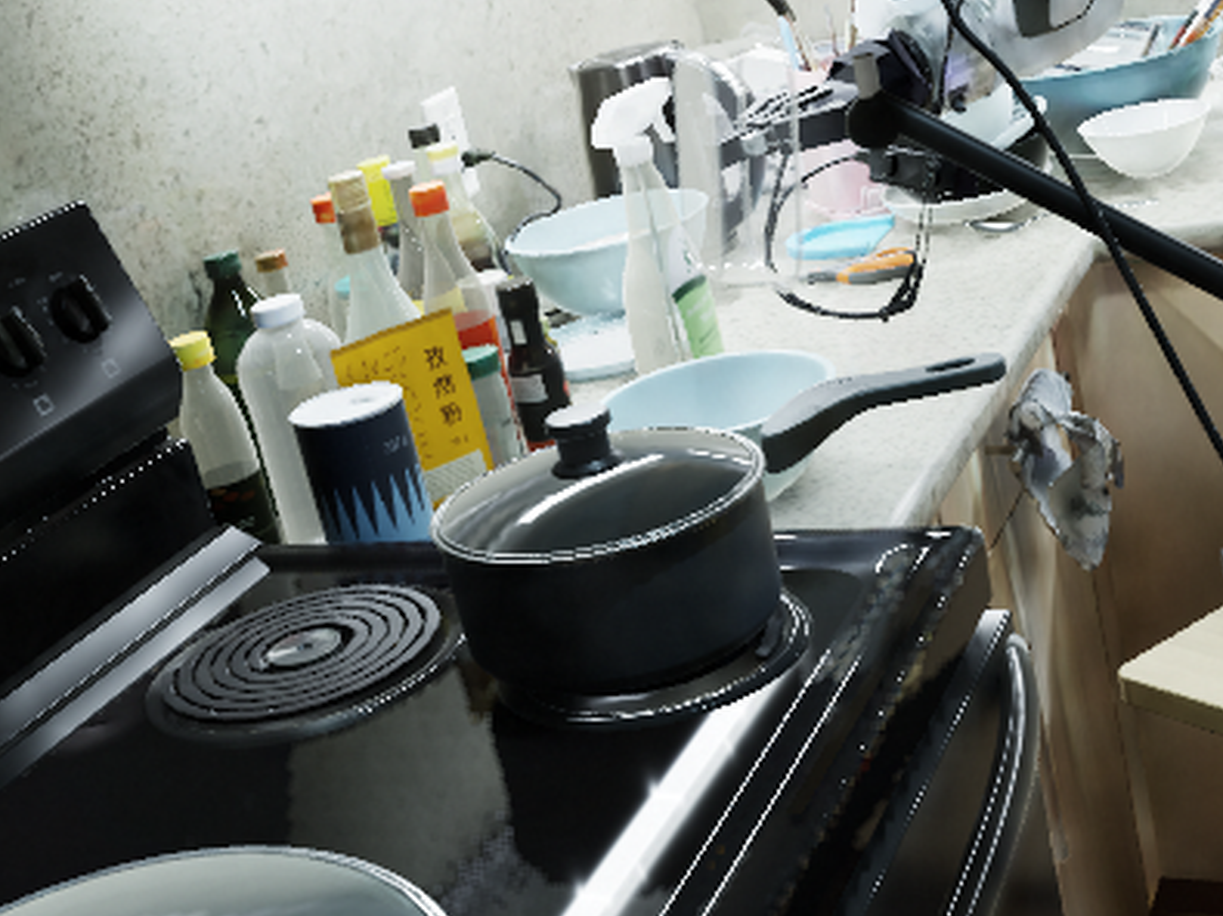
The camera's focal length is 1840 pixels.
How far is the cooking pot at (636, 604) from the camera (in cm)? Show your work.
Actual size ~ 18.0 cm
Edges: (464, 638), (779, 567)
Size in pixels = sqrt((779 - 464)**2 + (638 - 567)**2) = 323 px
Distance = focal length * actual size / size in pixels = 1840 * 18.0 / 323 = 102.5 cm
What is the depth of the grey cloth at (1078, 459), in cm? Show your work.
Actual size ~ 8.6 cm
Edges: (1028, 499), (1108, 436)
Size in pixels = sqrt((1108 - 1028)**2 + (499 - 436)**2) = 102 px
Distance = focal length * actual size / size in pixels = 1840 * 8.6 / 102 = 155.1 cm
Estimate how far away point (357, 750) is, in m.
1.05
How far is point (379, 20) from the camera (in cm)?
187.2
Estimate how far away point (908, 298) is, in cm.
148.1
